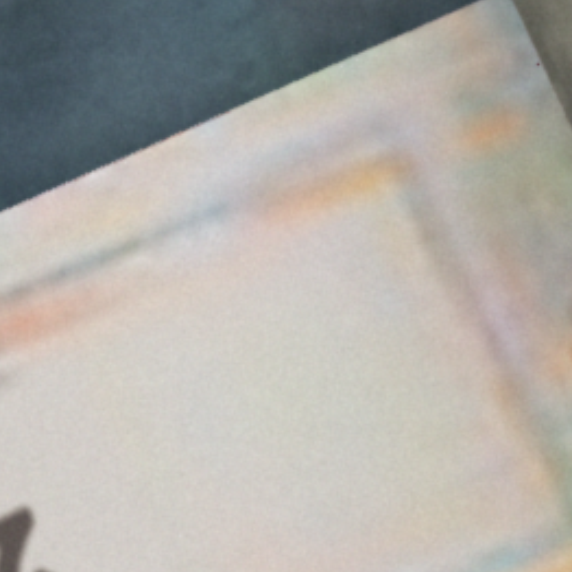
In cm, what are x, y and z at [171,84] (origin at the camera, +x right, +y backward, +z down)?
(-1.4, -37.2, -2.5)

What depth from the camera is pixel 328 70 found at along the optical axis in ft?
1.104

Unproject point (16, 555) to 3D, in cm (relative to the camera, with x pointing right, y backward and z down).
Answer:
(-2.9, -32.0, 2.9)

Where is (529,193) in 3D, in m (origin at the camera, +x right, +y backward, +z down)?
(0.027, -0.334, -0.010)

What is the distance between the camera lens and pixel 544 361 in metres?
0.329

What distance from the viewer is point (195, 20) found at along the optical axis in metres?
0.374

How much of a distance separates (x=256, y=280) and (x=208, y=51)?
0.173 ft

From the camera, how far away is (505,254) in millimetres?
332

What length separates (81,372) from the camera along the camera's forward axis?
0.326m

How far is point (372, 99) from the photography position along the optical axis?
0.336m

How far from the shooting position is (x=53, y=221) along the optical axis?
33.0 cm

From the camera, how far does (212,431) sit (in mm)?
325

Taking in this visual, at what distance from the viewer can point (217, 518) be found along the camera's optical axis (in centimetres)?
32.2
